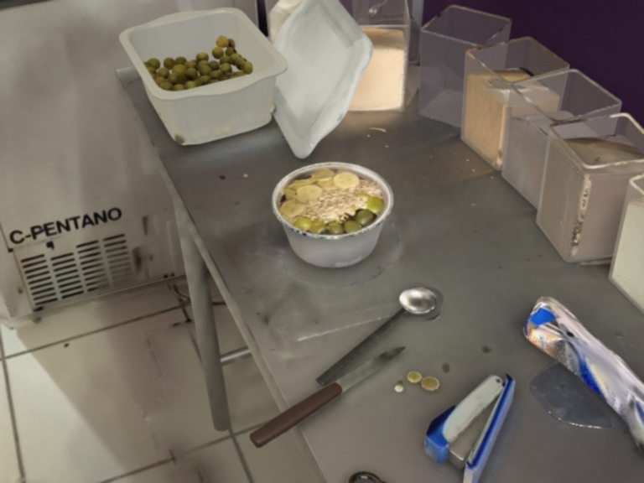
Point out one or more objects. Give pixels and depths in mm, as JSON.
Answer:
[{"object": "small knife", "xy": [296, 411], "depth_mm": 790}, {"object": "white plastic grape container", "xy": [184, 109], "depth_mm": 1096}]

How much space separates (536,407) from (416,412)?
11.4 centimetres

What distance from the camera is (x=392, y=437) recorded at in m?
0.780

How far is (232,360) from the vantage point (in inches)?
67.10

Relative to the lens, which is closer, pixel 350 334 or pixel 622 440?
pixel 622 440

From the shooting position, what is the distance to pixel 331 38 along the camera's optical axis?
112.0 cm

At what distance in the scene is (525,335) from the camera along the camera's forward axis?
859 millimetres

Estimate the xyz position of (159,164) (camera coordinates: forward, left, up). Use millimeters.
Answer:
(1152, 220, 104)

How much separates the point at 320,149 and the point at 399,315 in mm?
335

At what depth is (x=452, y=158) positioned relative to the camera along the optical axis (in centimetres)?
111.3

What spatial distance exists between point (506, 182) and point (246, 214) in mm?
331

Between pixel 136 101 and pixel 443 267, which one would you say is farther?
pixel 136 101

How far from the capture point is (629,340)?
0.862 m

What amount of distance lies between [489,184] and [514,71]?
157mm

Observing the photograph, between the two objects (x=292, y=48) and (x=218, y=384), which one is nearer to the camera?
(x=292, y=48)

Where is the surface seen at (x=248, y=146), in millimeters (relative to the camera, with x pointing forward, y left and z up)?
(1149, 100, 129)

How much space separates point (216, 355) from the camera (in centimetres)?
166.8

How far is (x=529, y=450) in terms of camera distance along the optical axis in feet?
2.507
